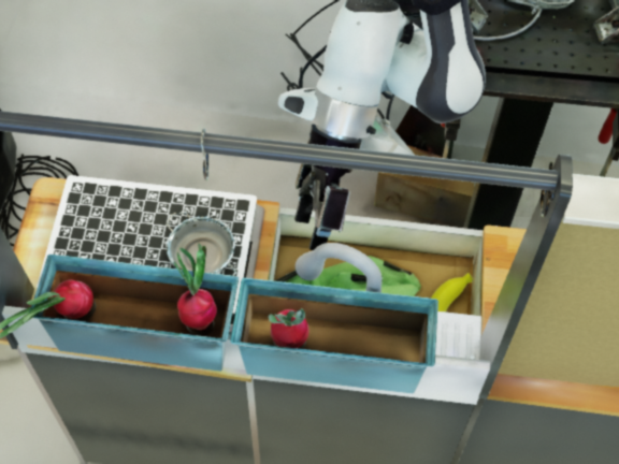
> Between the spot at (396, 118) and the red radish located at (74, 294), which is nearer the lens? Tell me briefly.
The red radish located at (74, 294) sits closer.
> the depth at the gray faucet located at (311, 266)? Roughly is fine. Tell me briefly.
Maybe 1.4 m.
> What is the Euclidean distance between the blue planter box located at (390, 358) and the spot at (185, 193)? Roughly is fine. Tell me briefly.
roughly 0.4 m
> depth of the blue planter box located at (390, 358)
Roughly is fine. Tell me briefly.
I'd estimate 1.3 m.
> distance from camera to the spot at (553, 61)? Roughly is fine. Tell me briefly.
The spot at (553, 61) sits about 1.5 m away.
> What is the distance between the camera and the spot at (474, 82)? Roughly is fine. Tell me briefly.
Approximately 1.3 m.
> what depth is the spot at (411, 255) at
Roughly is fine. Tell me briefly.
Close to 1.6 m.
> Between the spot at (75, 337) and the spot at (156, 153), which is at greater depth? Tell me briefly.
The spot at (156, 153) is more distant.
